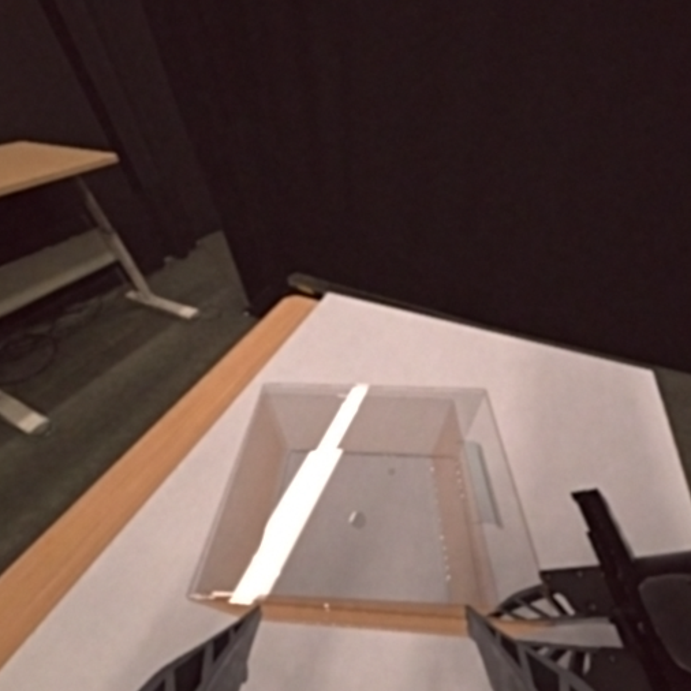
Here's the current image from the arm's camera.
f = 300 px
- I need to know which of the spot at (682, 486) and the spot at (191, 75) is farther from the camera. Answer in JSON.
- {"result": "spot at (191, 75)"}
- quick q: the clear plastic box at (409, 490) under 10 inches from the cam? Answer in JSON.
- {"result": true}
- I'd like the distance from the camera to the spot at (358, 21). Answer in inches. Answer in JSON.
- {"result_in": 41.7}
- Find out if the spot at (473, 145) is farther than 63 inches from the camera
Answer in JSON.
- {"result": false}
